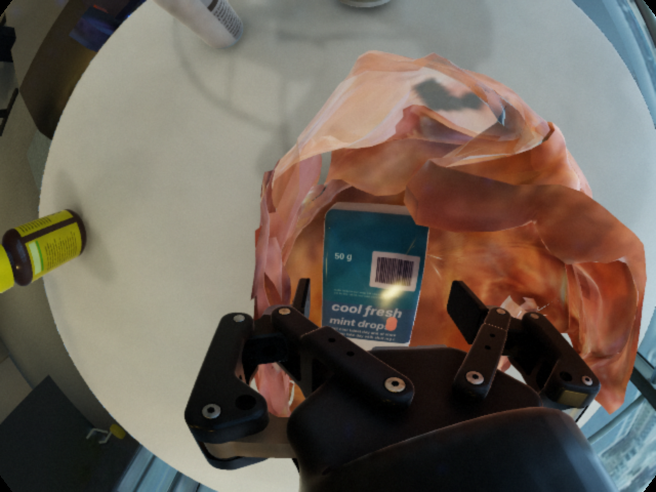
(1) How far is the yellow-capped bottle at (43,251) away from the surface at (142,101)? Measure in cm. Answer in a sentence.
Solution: The 3D distance between the yellow-capped bottle at (43,251) and the surface at (142,101) comes to 14.9cm.
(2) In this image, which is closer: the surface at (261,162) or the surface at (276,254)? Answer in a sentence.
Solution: Of the surface at (276,254) and the surface at (261,162), the one nearer the lens is the surface at (276,254).
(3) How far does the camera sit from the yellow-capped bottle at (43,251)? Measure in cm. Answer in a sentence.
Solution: The distance between the lens and the yellow-capped bottle at (43,251) is 14.1cm.
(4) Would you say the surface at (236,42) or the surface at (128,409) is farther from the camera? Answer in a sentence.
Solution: Seen from the camera, of the surface at (236,42) and the surface at (128,409) the further one is the surface at (128,409).
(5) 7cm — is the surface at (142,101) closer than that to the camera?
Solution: No.
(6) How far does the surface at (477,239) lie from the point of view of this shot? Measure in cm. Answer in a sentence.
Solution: The camera sees the surface at (477,239) at a depth of 17.8cm.
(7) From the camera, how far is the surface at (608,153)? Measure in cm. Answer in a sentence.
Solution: The distance between the lens and the surface at (608,153) is 14.6cm.
